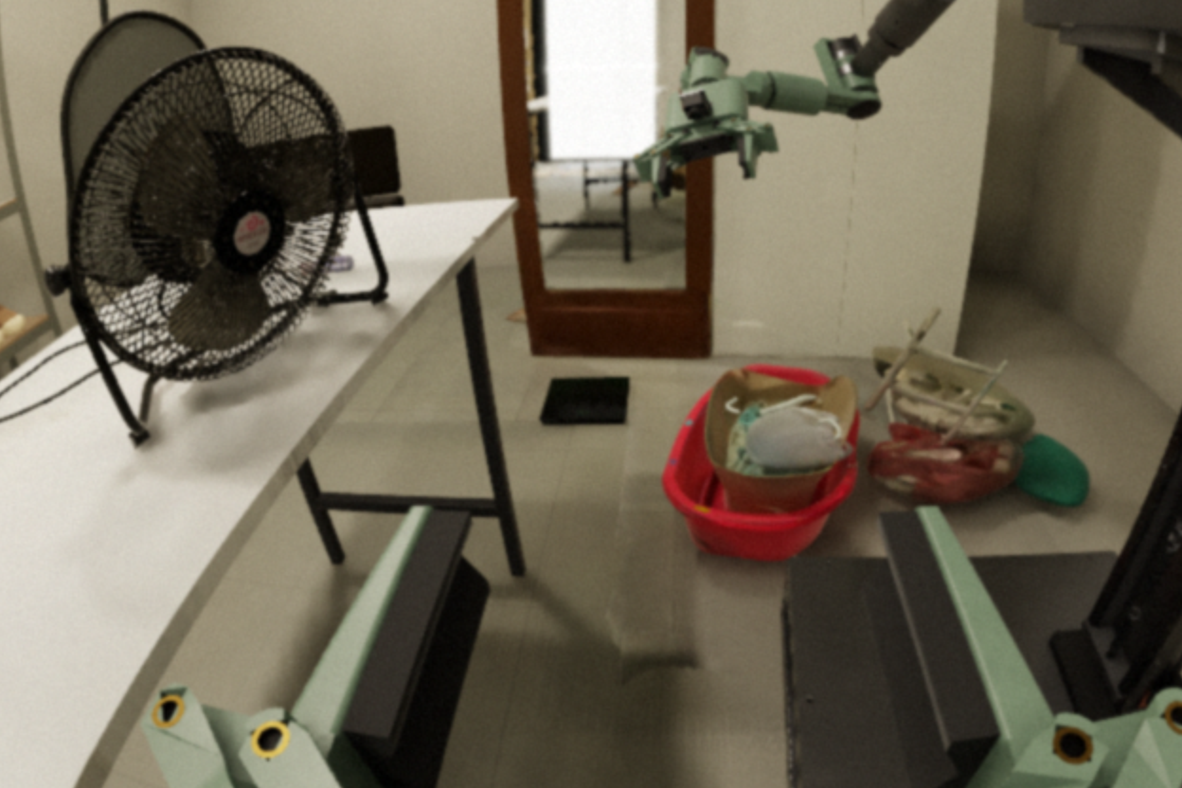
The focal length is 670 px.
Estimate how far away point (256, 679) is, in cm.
112.3
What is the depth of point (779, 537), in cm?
141.8
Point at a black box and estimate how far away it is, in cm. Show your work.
Location: (561, 410)
Edge pixels: (543, 401), (626, 401)
Size in pixels = 626 − 543 = 83 px
Real size ≈ 26.3 cm
Distance = focal length × real size / size in pixels = 670 × 26.3 / 83 = 212.3 cm
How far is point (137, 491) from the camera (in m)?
0.390
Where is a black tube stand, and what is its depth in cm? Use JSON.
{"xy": [139, 432], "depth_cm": 43.0}
